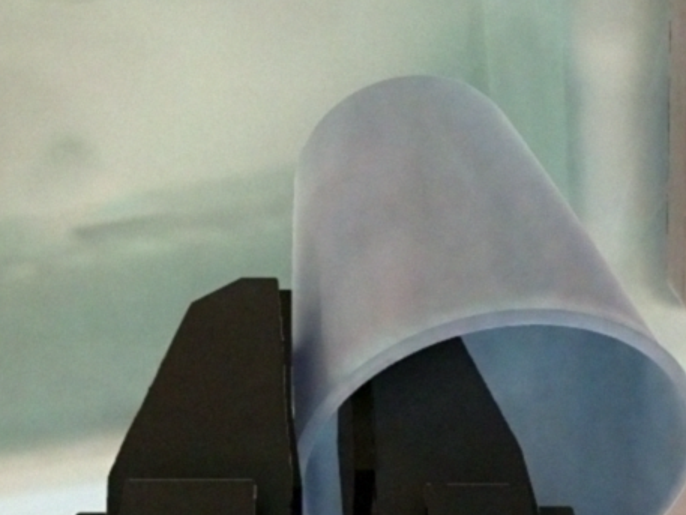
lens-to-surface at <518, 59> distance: 224 mm
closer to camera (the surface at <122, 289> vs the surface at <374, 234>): the surface at <374, 234>
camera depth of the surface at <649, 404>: 148 mm
